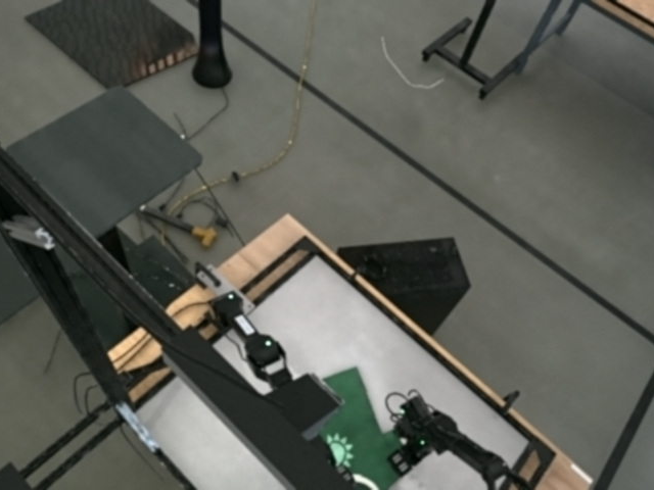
Operator: depth of the spot at (206, 298) relative to the spot at (403, 432), how much more
Give it in m. Use a full sentence.
Robot: Along the optical axis, the spot at (206, 298) is offset behind the spot at (403, 432) by 0.26 m.
Operator: Judging by depth only, is the spot at (441, 369) nearer to the viewer than the spot at (172, 213)?
Robot: yes
Operator: Which is the more faraway one, the spot at (87, 114) or the spot at (461, 352)? Use a full sentence.
Robot: Between the spot at (87, 114) and the spot at (461, 352), the greater distance from the camera belongs to the spot at (461, 352).
